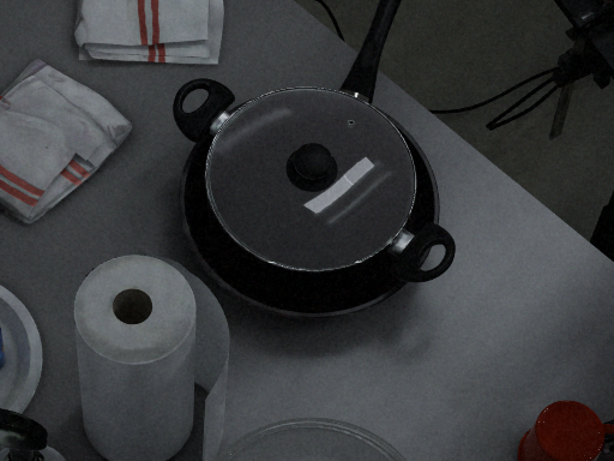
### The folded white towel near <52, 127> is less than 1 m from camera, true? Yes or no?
No.

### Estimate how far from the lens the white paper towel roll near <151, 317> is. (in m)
2.13

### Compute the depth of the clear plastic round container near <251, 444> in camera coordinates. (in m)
2.31

